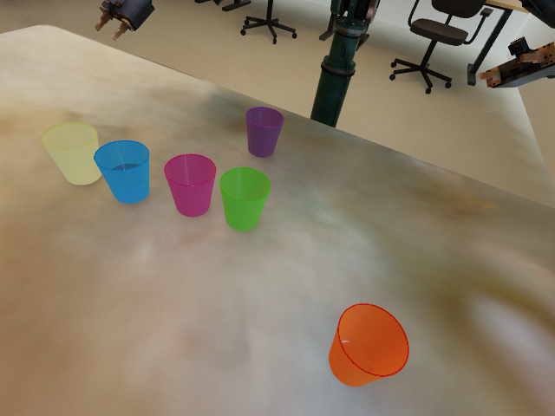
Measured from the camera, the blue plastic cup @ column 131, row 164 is 53.7 cm away.
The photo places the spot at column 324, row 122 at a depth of 141.2 cm.
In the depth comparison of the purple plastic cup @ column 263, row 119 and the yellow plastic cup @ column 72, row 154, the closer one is the yellow plastic cup.
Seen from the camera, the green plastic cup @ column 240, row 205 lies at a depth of 46.2 cm.
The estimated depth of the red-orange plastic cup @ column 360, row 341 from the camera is 40.8 cm.
